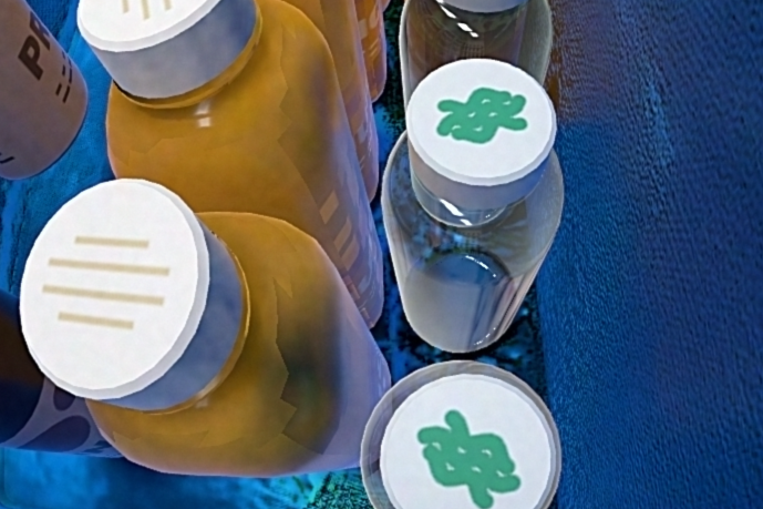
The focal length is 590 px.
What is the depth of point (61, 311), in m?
0.085
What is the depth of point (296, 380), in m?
0.117
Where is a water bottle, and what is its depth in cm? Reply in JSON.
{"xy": [493, 161], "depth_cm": 14.7}
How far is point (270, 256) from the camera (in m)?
0.123
